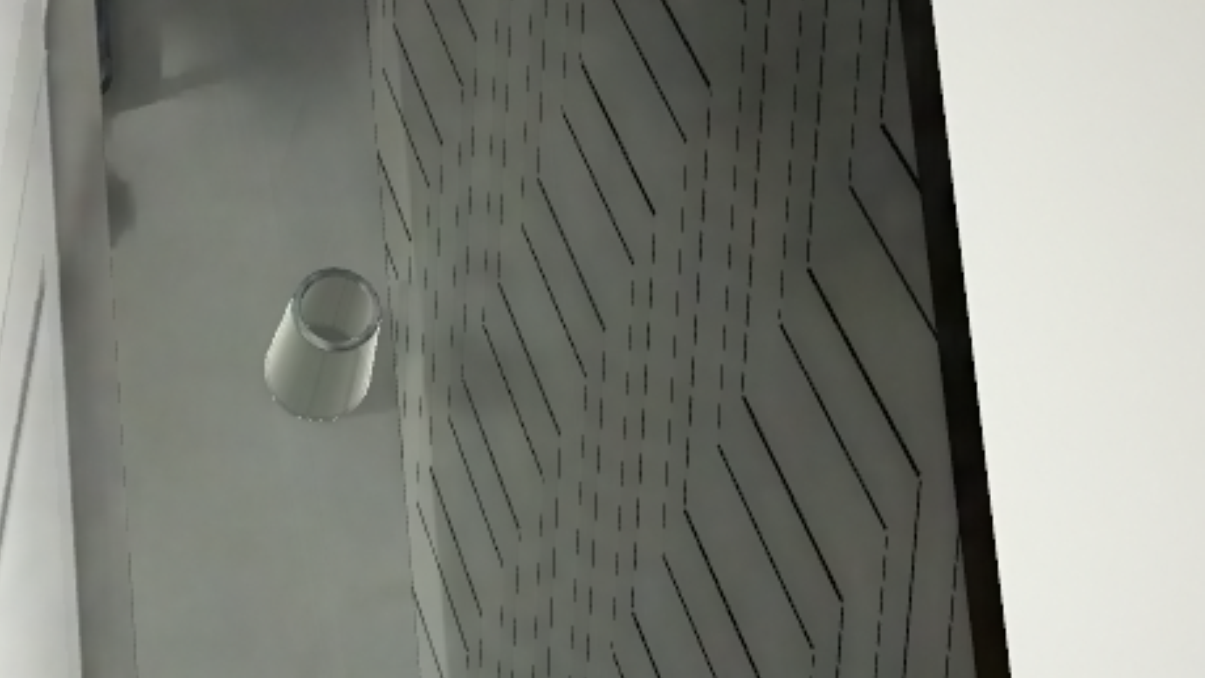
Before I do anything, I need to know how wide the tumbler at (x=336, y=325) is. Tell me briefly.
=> About 6 cm across.
